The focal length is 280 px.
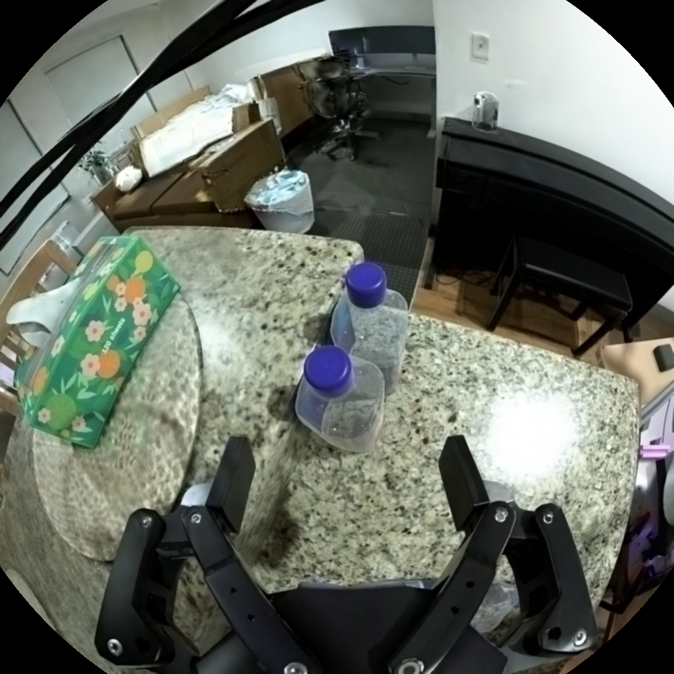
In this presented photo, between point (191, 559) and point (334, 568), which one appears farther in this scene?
point (334, 568)

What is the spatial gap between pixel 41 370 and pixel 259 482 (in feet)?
0.82

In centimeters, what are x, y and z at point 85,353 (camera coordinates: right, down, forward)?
(-25.0, 1.7, 20.0)

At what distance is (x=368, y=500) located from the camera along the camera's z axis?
10.79 inches

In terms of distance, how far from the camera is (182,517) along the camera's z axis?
0.07 meters

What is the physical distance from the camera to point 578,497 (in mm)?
216

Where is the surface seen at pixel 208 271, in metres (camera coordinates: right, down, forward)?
(-0.162, -0.083, 0.322)

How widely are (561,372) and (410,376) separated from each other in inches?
8.77

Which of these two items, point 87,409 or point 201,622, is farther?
point 87,409

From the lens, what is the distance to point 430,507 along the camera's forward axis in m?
0.26

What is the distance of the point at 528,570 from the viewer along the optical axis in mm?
61

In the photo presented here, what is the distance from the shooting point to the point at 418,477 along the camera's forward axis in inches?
10.94

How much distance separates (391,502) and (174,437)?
0.23m

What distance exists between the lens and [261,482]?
0.663 ft

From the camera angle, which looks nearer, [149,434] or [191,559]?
[191,559]

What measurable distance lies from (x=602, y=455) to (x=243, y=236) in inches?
22.55

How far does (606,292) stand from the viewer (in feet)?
2.40
